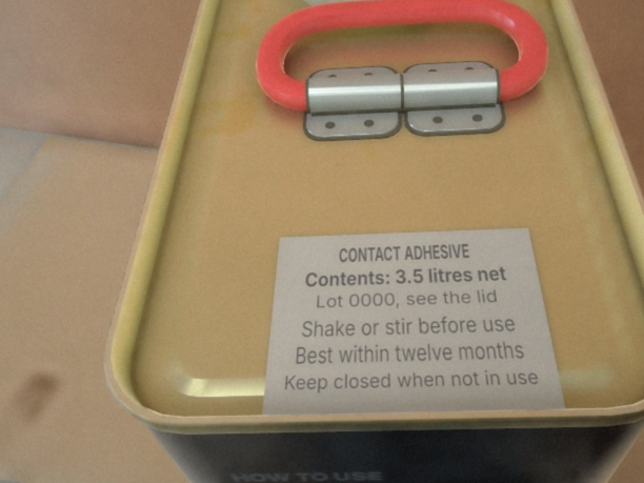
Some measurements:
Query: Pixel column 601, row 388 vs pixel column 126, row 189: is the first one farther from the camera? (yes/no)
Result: no
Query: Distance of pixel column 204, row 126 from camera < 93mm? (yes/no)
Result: no
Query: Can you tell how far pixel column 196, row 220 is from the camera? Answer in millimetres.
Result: The range from the camera to pixel column 196, row 220 is 124mm.
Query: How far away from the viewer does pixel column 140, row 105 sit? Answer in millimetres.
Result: The image puts pixel column 140, row 105 at a depth of 480mm.
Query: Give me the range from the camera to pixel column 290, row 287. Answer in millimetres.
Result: From the lens, pixel column 290, row 287 is about 112mm away.
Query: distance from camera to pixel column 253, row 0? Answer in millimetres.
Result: The depth of pixel column 253, row 0 is 170mm.
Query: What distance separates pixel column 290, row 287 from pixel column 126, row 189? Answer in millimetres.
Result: Between pixel column 290, row 287 and pixel column 126, row 189, the distance is 396mm.
